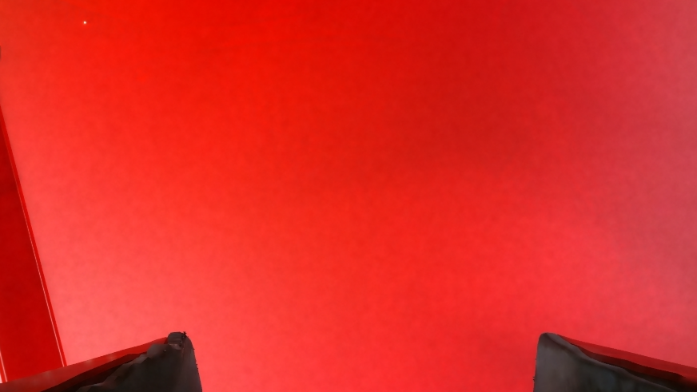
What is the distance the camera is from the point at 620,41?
0.709 feet

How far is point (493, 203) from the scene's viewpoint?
0.20m

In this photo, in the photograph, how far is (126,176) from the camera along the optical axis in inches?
7.77

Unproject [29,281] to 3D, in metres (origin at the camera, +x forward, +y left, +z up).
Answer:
(0.186, 0.094, -0.025)

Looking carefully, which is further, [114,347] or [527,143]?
[527,143]

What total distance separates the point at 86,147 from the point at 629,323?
0.575 ft

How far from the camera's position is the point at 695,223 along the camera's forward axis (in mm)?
204

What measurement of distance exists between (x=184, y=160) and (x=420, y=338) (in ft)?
0.30

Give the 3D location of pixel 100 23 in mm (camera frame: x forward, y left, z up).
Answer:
(208, 81, 57)

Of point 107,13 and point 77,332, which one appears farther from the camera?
point 107,13

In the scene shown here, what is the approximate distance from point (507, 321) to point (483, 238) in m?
0.03

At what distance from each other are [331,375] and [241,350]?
0.03 m

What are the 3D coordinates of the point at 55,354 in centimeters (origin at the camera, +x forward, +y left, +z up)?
(18.4, 8.5, -4.6)

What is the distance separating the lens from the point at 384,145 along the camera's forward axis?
20.4 cm

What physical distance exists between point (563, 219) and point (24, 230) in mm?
165

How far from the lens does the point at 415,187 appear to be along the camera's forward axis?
202mm

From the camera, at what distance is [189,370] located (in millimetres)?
80

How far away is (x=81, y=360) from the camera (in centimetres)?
18.5

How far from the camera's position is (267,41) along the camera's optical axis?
209 mm

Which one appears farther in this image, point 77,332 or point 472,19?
point 472,19

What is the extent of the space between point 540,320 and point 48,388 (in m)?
0.17
